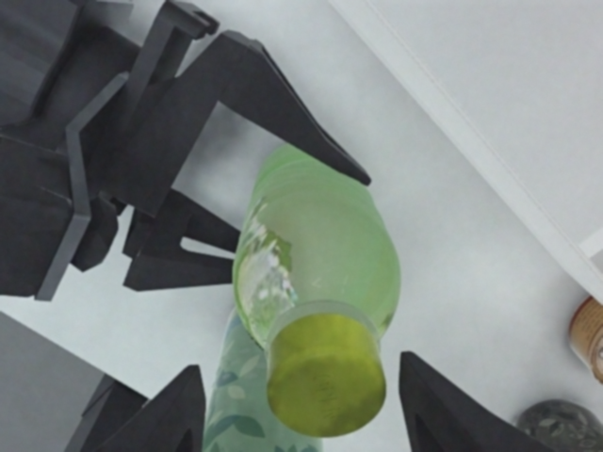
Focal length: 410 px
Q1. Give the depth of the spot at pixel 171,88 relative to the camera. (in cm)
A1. 13.7 cm.

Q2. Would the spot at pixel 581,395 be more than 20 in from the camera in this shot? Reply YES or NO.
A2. NO

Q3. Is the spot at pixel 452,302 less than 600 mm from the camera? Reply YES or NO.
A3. YES

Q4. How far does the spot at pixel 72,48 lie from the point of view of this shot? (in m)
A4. Around 0.134 m.

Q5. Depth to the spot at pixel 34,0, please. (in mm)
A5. Depth: 124 mm.

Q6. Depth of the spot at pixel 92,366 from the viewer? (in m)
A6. Around 1.264 m.

